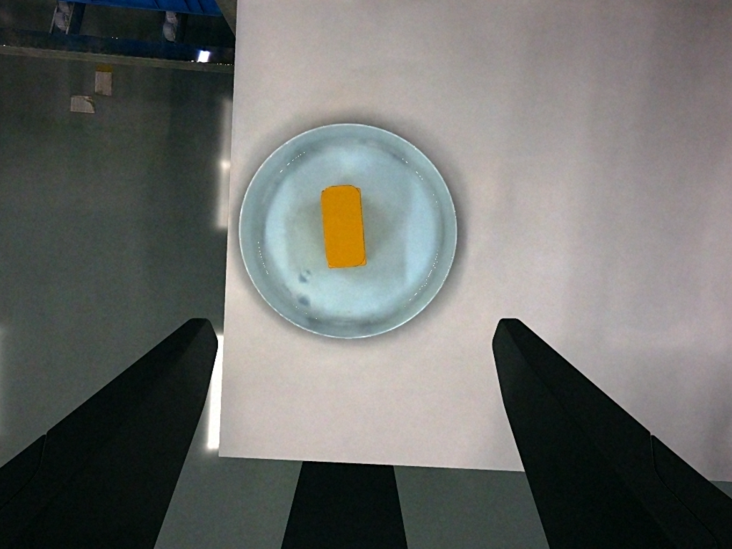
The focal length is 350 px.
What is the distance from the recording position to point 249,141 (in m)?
0.307

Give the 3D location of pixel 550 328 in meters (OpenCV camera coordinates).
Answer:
(0.176, 0.051, 0.328)

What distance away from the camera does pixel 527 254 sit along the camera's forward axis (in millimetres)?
322

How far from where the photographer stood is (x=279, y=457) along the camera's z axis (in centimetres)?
33.2

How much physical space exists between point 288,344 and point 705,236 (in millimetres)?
405

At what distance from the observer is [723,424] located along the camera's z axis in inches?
13.44

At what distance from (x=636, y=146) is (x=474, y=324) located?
219mm

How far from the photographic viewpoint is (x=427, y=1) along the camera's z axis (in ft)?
0.987

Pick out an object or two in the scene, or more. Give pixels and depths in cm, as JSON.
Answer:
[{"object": "yellow block", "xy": [339, 247], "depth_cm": 25.6}]

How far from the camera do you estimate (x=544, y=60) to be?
0.308 metres

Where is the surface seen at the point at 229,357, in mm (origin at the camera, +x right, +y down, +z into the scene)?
(-128, 78, 322)

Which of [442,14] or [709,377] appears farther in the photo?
[709,377]

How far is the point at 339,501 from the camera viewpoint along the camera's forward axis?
1.482 ft

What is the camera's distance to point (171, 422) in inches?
2.79

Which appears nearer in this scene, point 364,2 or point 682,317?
point 364,2

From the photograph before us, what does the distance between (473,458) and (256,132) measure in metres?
0.368
